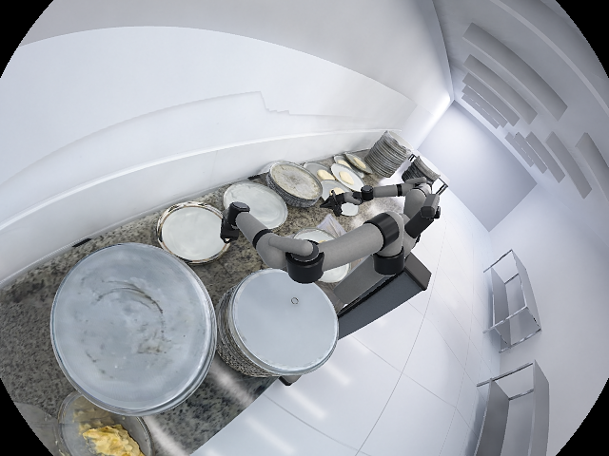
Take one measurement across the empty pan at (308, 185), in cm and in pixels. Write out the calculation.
Physical span ≈ 36.9 cm
Edges: (270, 167), (322, 193)
Apparent span = √((322 - 270)² + (193 - 167)²) = 58 px
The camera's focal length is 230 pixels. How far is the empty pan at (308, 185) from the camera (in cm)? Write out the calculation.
Depth = focal length × physical span / apparent span = 230 × 36.9 / 58 = 146.3 cm
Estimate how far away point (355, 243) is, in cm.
53.1
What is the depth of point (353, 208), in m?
1.66
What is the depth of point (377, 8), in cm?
91.0
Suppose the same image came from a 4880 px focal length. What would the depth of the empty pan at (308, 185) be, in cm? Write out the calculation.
Depth = focal length × physical span / apparent span = 4880 × 36.9 / 58 = 3104.7 cm
